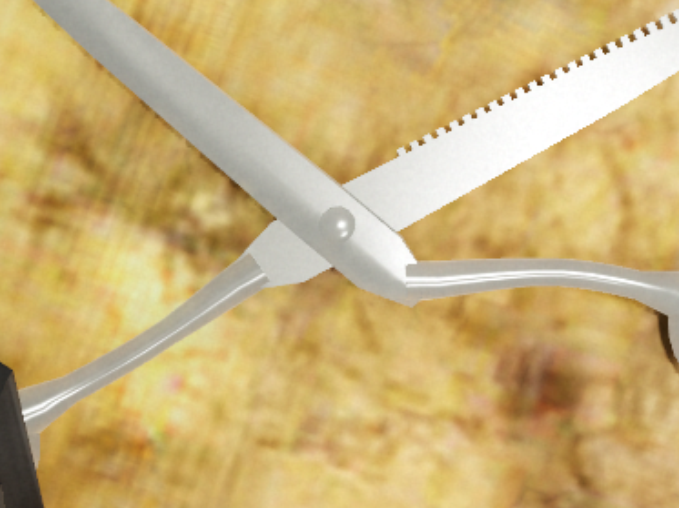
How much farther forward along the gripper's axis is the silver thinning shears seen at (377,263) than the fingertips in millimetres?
around 50 millimetres
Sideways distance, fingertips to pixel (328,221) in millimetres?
left by 7 millimetres
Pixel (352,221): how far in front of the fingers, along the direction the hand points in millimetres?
around 53 millimetres
